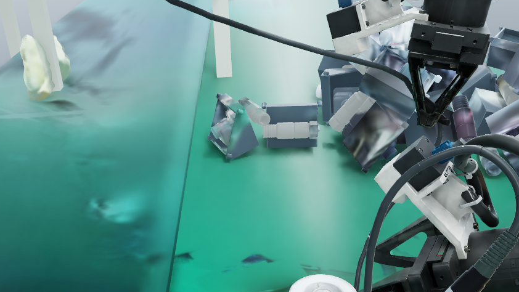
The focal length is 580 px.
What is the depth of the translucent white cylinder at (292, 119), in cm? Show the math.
Actual span ≈ 7.7 cm
Endpoints: (292, 103), (293, 147)
Span in the image = √((293 - 292)² + (147 - 103)²) = 44 px
Depth = focal length × actual span / span in the image = 580 × 7.7 / 44 = 101.5 cm
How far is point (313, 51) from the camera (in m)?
0.53
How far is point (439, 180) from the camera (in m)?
0.44
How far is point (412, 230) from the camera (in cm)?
53.4
